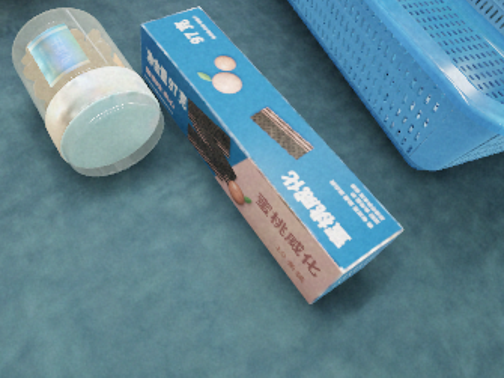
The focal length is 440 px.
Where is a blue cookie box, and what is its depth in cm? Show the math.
Location: (199, 74)
Endpoints: (213, 174), (297, 111)
Size in pixels = √((297 − 213)² + (174 − 111)²) = 105 px
Actual size ≈ 7.1 cm
Depth = focal length × actual size ÷ size in pixels = 440 × 7.1 ÷ 105 = 29.8 cm
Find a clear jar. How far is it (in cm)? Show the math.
Location: (38, 65)
Endpoints: (21, 79), (106, 32)
Size in pixels = √((106 − 21)² + (79 − 32)²) = 97 px
Actual size ≈ 6.2 cm
Depth = focal length × actual size ÷ size in pixels = 440 × 6.2 ÷ 97 = 28.1 cm
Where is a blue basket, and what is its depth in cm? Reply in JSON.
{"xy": [461, 134], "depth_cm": 27.3}
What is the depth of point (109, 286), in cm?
25.2
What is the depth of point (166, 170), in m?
0.304
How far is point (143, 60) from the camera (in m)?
0.334
